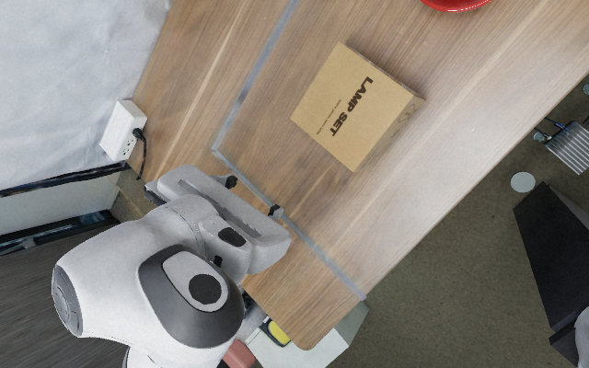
Q1. Which of the cardboard box at (x=364, y=107) and the white power socket box at (x=112, y=142) is at the greater distance from the camera? Format: JSON
A1. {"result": "white power socket box"}

Q2. What is the depth value of the spot at (x=170, y=273)? (in centimeters) Format: JSON
A2. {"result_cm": 33.9}

Q3. What depth does the camera see the spot at (x=485, y=141) at? (in centimeters) Format: JSON
A3. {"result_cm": 59.0}

Q4. Depth check: which is nearer the camera, the spot at (x=485, y=235) or the spot at (x=151, y=226)? Format: JSON
A4. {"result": "spot at (x=151, y=226)"}

